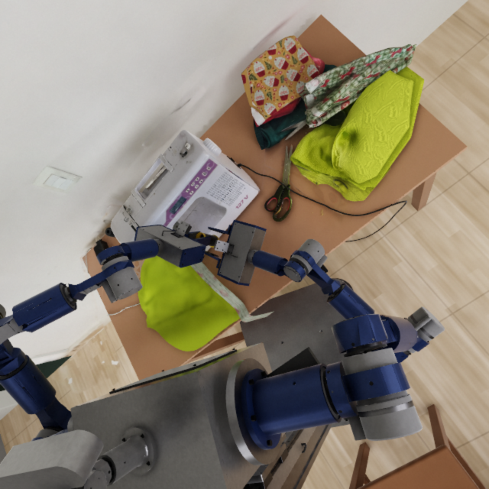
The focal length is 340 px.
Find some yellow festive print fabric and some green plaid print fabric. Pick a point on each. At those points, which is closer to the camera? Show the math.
Yellow festive print fabric: at (280, 80), depth ≈ 102.7 cm
Green plaid print fabric: at (358, 71), depth ≈ 93.2 cm
Compare the depths: 93.2 < 102.7
Closer: green plaid print fabric
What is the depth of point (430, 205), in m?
1.578
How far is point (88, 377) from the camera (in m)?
2.374
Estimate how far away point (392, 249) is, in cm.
162.9
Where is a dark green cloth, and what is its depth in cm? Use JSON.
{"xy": [263, 133], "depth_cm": 109.1}
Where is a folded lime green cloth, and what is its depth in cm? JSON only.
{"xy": [313, 150], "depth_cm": 101.4}
